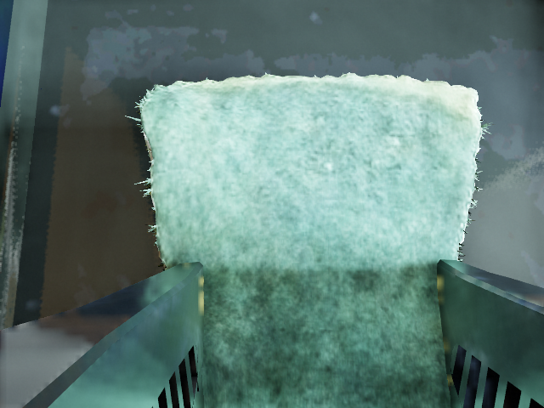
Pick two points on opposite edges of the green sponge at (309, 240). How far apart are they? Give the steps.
True size ≈ 4.9 cm
Opposite edges: (156, 240), (463, 240)
Size in pixels = 463 - 156 = 307 px
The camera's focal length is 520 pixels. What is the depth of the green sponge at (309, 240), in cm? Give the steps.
Distance = focal length × true size / size in pixels = 520 × 4.9 / 307 = 8.3 cm
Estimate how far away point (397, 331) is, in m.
0.080
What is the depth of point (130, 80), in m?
0.133
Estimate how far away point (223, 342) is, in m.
0.080
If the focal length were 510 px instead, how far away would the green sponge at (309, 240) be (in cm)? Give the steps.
Distance = focal length × true size / size in pixels = 510 × 4.9 / 307 = 8.1 cm
